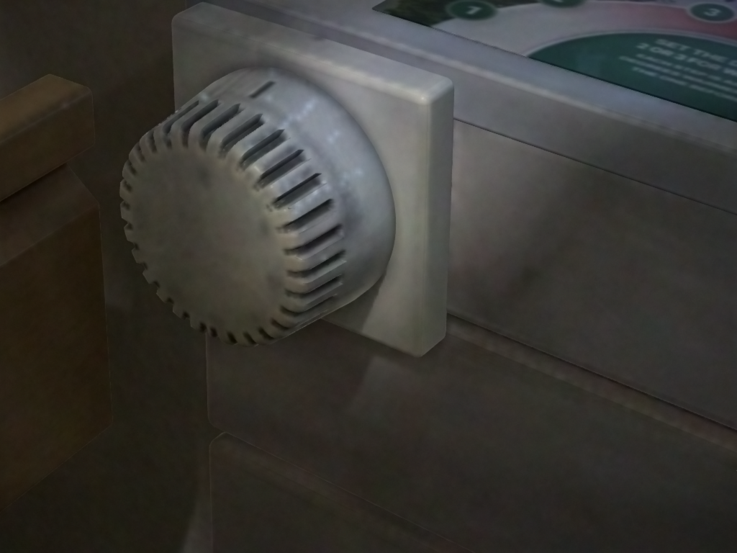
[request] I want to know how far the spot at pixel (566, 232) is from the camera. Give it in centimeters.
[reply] about 39cm
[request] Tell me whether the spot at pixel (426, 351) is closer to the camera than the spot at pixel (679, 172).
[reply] no
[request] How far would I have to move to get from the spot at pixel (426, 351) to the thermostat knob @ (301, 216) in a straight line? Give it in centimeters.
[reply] about 6cm
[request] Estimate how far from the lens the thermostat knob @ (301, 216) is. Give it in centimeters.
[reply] about 38cm
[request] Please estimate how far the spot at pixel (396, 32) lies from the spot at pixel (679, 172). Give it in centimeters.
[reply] about 8cm
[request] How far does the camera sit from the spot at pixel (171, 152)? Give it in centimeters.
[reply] about 39cm
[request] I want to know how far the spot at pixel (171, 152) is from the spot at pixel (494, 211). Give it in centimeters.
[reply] about 8cm
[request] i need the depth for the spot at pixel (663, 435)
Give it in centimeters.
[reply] about 40cm
